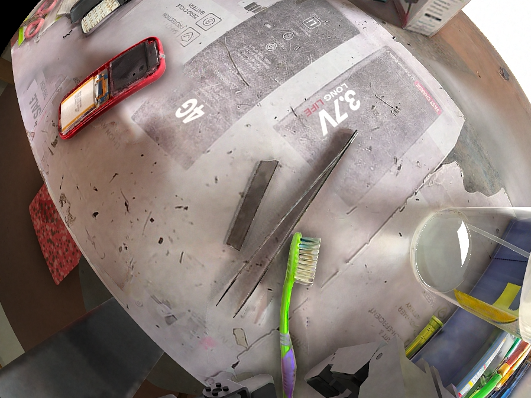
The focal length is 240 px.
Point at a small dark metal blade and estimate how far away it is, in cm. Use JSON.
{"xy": [253, 204], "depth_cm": 14.3}
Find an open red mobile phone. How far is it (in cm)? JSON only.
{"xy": [94, 102], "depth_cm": 11.7}
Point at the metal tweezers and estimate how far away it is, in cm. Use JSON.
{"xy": [350, 141], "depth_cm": 13.8}
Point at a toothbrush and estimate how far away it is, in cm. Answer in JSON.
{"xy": [301, 272], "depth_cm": 13.8}
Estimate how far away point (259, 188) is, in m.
0.142
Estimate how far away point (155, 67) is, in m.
0.120
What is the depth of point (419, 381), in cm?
6.6
